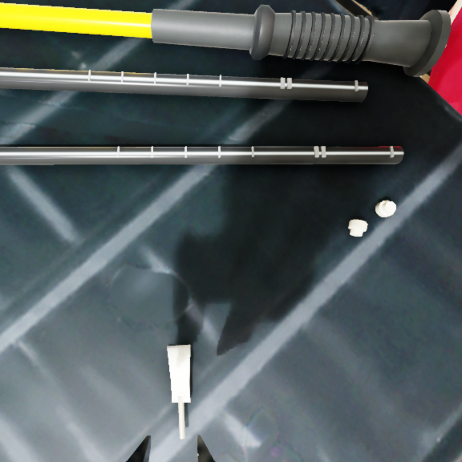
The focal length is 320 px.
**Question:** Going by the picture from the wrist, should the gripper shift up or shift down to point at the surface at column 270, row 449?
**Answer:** Down.

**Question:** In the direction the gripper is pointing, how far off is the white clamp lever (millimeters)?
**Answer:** 49 millimeters.

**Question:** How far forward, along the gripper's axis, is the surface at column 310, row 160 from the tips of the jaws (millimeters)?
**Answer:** 67 millimeters.

